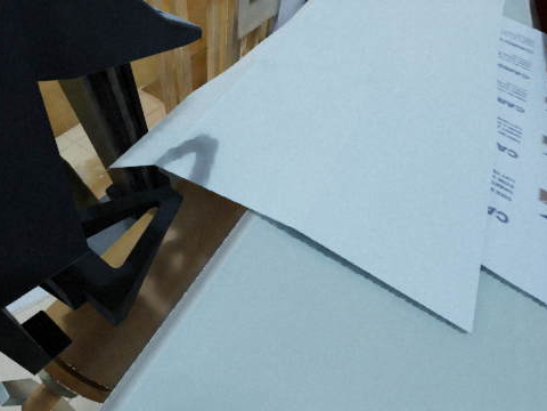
The direct distance between the spot at pixel 81,202 and the white sheet at 344,163 works out to 29.6 inches.
The distance between the lens and the white sheet at 344,163 is 5.2 inches.
The camera sees the spot at pixel 486,55 at a depth of 9.2 inches.
The camera sees the spot at pixel 393,209 at a depth of 4.9 inches.
Measured from the camera, the spot at pixel 284,363 is 3.4 inches away.
Of the two, the spot at pixel 307,48 and the spot at pixel 389,159, the farther is the spot at pixel 307,48.
The camera depth at the spot at pixel 112,158 is 22.0 inches.
Going straight from the spot at pixel 393,209 to the spot at pixel 389,159 covers 1.2 inches.
